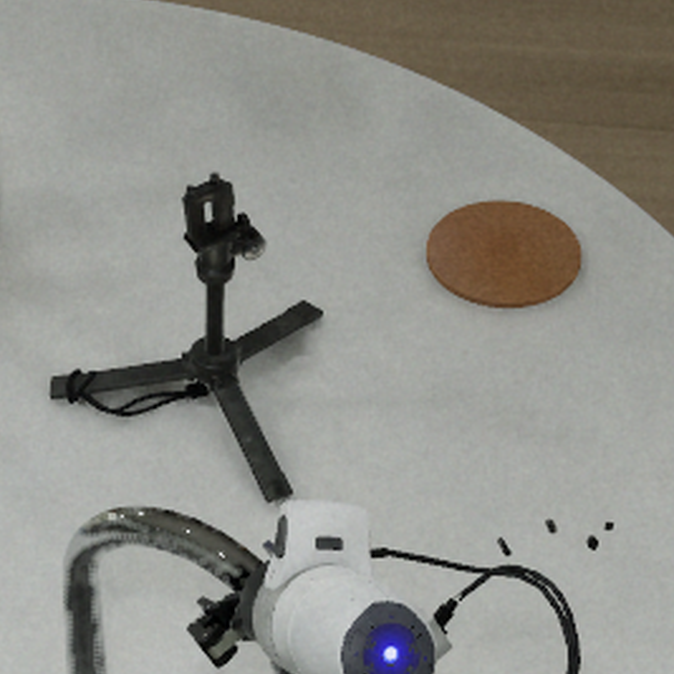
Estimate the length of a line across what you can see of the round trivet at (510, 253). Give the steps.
Actual size ~ 17.1 cm
Endpoints: (426, 253), (580, 253)
Size in the image = 580 - 426 = 154 px
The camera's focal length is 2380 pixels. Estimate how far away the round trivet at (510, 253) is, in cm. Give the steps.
Distance = focal length * actual size / size in the image = 2380 * 17.1 / 154 = 264.3 cm
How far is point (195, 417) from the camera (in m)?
2.54
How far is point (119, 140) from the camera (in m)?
2.84
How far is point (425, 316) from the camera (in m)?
2.62
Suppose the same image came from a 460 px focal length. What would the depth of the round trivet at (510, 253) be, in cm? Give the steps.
Distance = focal length * actual size / size in the image = 460 * 17.1 / 154 = 51.1 cm
